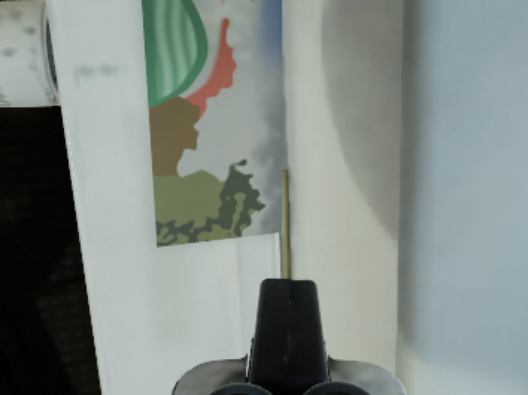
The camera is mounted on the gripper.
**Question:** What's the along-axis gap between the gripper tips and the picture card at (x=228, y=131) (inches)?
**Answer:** Still 6.5 inches.

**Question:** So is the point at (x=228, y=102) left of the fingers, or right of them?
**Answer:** left

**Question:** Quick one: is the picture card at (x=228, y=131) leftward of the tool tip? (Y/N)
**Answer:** Y.

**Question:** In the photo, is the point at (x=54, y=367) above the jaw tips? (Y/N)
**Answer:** N.

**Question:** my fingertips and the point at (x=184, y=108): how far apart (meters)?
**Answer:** approx 0.172 meters

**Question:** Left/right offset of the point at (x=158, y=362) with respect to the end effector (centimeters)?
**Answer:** That's 8.2 centimeters to the left.

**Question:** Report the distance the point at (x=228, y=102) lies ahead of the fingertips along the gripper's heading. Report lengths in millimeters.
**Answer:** The point at (x=228, y=102) is 166 millimeters ahead.

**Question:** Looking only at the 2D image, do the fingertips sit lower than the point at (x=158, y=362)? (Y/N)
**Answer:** N.

